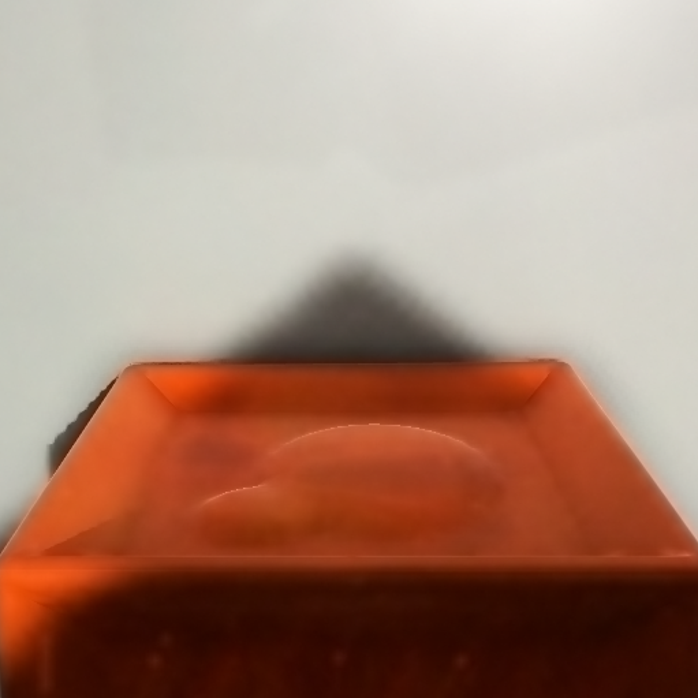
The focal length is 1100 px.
Input: Estimate the camera's range to the spot at pixel x=413, y=488.
Output: About 9.9 centimeters.
Input: Estimate the camera's range to the spot at pixel x=239, y=60.
Output: About 12.2 centimeters.
Input: Estimate the camera's range to the spot at pixel x=523, y=420.
Output: About 12.1 centimeters.
Input: Estimate the camera's range to the spot at pixel x=414, y=217.
Output: About 12.7 centimeters.
Input: Estimate the camera's range to the spot at pixel x=570, y=450.
Output: About 10.8 centimeters.
Input: Estimate the camera's range to the spot at pixel x=53, y=309.
Output: About 13.0 centimeters.
Input: If you measured straight from the spot at pixel x=523, y=420 to the spot at pixel x=413, y=488 with a ruler, what would you get?
Output: About 2.6 centimeters.
Input: depth from camera for the spot at pixel x=454, y=686
Output: About 8.6 centimeters.
